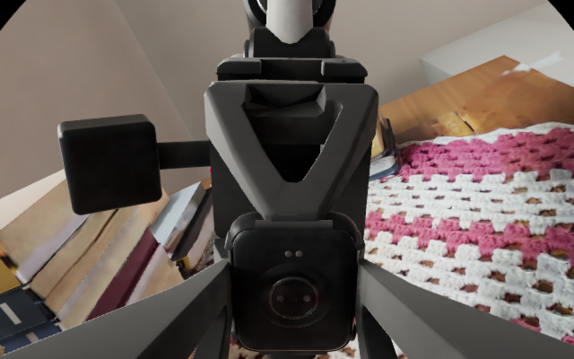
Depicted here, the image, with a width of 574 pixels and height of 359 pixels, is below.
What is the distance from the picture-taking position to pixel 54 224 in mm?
279

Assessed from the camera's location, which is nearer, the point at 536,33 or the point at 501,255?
the point at 501,255

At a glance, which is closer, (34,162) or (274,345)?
(274,345)

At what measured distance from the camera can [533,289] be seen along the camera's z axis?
0.906 ft

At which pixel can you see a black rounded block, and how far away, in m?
[300,269], 0.117 m

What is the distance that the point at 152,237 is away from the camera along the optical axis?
378 mm

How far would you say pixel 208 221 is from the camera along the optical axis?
56.8 cm

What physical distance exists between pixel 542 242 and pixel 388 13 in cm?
167.5

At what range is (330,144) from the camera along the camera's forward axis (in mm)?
143

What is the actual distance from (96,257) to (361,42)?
172.1 cm

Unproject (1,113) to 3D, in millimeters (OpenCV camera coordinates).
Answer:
(-629, -145, 970)

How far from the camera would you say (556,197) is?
1.117ft

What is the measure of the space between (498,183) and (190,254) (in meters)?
0.32

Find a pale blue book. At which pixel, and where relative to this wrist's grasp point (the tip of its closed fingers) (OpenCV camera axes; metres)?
(170,216), offset (-0.153, 0.019, 0.442)

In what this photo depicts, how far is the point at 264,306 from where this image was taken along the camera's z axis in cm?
12.1

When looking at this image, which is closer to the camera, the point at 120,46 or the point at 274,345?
the point at 274,345

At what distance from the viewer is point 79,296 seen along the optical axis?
0.28 meters

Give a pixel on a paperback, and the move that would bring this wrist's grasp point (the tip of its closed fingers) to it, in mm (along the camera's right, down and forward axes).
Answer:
(27, 310), offset (-149, 45, 119)

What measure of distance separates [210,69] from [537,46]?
48.47 inches

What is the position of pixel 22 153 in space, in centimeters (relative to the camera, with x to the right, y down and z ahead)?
(-58.9, -5.7, 98.3)
